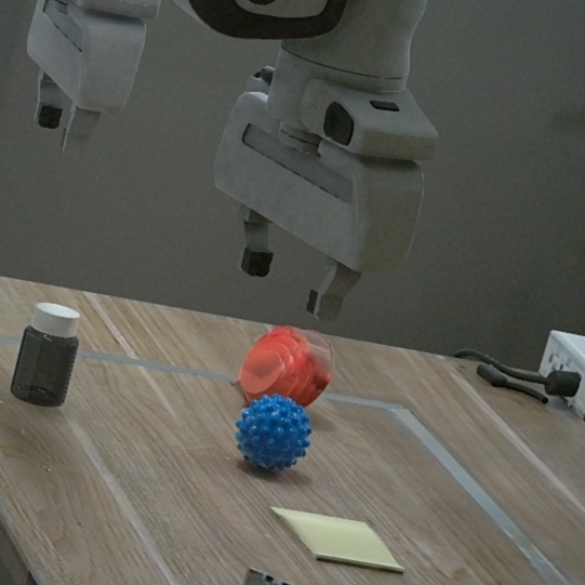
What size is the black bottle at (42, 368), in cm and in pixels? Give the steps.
Real size ≈ 6.0 cm
Endpoints: (34, 405), (51, 335)
Size in the image = √((51 - 34)² + (405 - 335)²) = 72 px
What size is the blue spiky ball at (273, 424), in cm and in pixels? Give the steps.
Real size ≈ 6.2 cm
Endpoints: (267, 470), (278, 394)
Size in the image = √((278 - 267)² + (470 - 394)²) = 77 px
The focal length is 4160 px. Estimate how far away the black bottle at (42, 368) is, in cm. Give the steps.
Depth = focal length × real size / size in the image = 4160 × 6.0 / 72 = 346.7 cm
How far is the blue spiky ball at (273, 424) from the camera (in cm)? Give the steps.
Depth = focal length × real size / size in the image = 4160 × 6.2 / 77 = 335.0 cm
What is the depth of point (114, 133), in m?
5.02
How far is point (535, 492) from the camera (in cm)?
352.5
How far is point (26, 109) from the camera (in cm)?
498.8
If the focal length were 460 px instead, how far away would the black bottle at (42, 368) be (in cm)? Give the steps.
Depth = focal length × real size / size in the image = 460 × 6.0 / 72 = 38.3 cm
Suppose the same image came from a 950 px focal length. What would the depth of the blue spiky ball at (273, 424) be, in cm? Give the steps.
Depth = focal length × real size / size in the image = 950 × 6.2 / 77 = 76.5 cm
